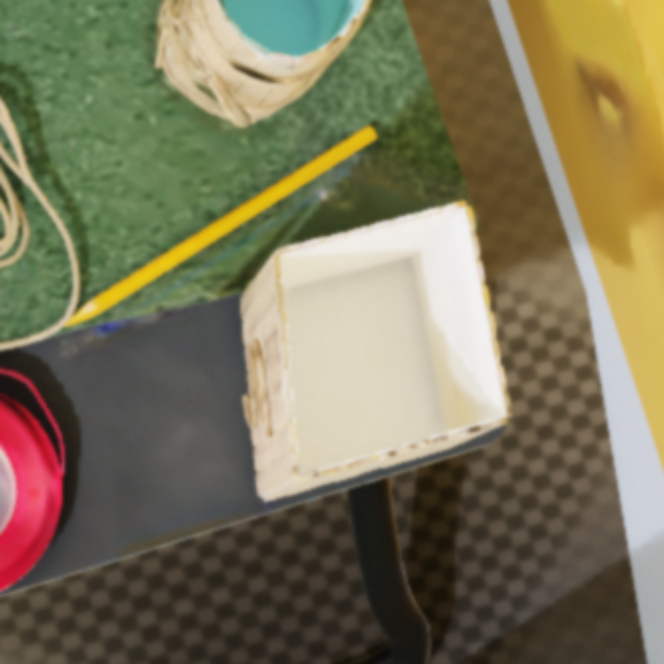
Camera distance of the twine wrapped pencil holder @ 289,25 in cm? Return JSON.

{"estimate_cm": 120.3}

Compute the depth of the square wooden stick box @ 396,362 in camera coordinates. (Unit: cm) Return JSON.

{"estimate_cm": 119.3}

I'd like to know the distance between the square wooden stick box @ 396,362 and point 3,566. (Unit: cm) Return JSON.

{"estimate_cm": 19.6}

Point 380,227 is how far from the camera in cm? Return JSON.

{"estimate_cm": 106.9}

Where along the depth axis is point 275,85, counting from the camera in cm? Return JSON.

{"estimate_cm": 111.5}

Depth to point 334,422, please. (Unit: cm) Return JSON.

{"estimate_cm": 118.5}

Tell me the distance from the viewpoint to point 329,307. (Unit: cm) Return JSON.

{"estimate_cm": 119.2}

